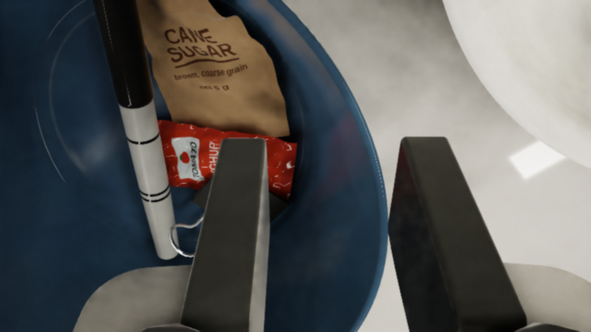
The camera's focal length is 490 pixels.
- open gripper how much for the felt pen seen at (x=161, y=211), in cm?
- 1.1 cm.
